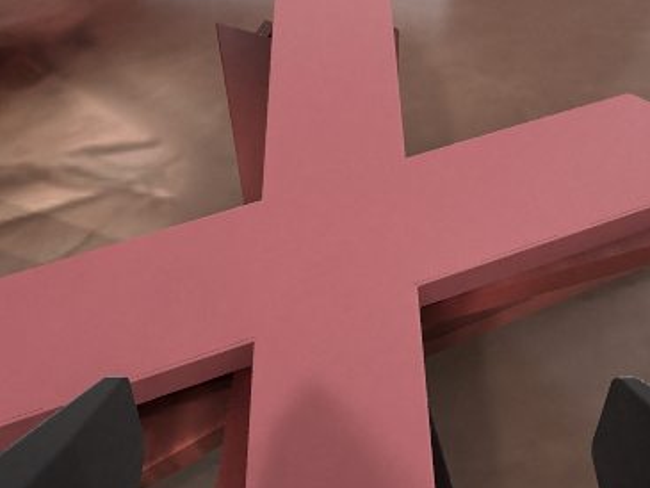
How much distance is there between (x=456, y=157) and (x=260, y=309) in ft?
0.205

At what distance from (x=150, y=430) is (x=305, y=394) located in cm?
4.3

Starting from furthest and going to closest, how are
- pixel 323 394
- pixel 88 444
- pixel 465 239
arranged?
pixel 465 239 > pixel 323 394 > pixel 88 444

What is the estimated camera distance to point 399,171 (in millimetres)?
160

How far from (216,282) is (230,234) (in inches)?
0.51

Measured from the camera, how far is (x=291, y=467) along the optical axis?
0.120 m

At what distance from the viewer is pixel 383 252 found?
147mm

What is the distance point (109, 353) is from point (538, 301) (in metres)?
0.115

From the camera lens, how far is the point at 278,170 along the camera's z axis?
161 millimetres

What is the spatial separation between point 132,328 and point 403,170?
0.239ft

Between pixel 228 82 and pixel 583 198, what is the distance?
11.5cm

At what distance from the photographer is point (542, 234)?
0.489 feet

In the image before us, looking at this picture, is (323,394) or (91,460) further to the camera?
(323,394)

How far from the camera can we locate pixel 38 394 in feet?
0.422

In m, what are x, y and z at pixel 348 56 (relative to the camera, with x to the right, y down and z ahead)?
(0.006, -0.052, 0.184)

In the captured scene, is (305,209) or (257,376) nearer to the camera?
(257,376)

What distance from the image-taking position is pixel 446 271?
0.471ft

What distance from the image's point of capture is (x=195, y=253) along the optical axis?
0.147 m

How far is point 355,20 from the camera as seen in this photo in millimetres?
193

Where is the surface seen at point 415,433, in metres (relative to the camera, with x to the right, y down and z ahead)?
(0.017, 0.036, 0.123)

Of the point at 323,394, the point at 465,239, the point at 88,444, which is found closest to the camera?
the point at 88,444

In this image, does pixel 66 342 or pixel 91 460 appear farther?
pixel 66 342

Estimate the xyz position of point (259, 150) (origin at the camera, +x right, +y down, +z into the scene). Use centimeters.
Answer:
(-1.9, -2.7, 19.6)
